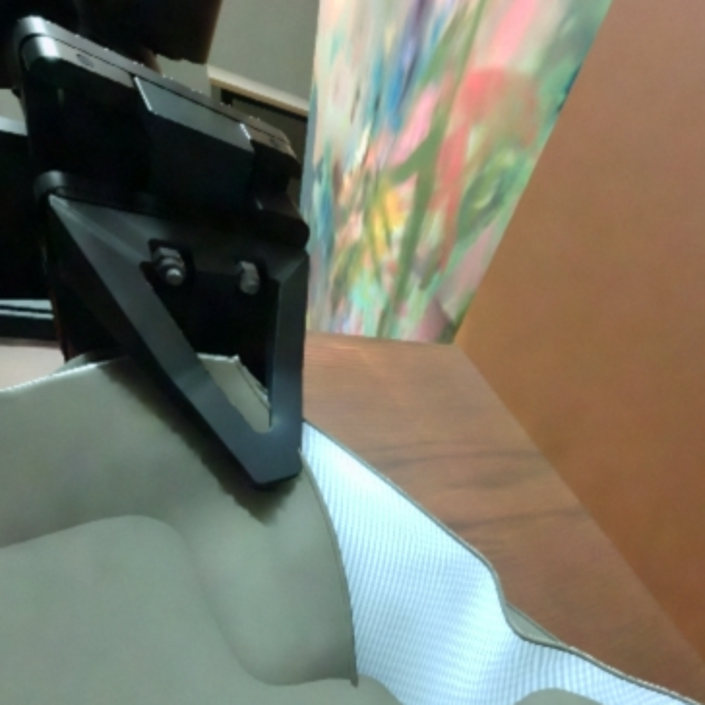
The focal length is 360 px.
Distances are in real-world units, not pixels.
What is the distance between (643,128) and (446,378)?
0.24 m

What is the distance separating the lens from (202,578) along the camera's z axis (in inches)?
3.16

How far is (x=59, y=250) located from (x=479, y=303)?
1.381 feet

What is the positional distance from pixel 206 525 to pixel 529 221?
1.370 ft

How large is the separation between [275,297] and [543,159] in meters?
0.38

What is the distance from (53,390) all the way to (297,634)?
0.270 feet

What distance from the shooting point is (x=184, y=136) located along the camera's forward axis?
11.5 cm

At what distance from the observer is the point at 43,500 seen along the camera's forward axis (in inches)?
3.13

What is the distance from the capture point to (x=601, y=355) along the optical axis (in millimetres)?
294

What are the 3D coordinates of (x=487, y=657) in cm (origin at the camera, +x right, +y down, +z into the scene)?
(3.8, 8.6, 7.6)

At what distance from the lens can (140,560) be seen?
0.259 feet

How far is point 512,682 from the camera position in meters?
0.07

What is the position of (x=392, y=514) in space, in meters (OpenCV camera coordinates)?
(0.012, 0.050, 0.096)

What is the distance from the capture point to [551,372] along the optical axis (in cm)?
33.8

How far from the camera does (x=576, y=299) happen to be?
0.33m

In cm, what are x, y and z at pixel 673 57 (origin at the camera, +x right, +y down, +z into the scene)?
(22.5, -18.3, 30.3)

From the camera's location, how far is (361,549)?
0.09 m
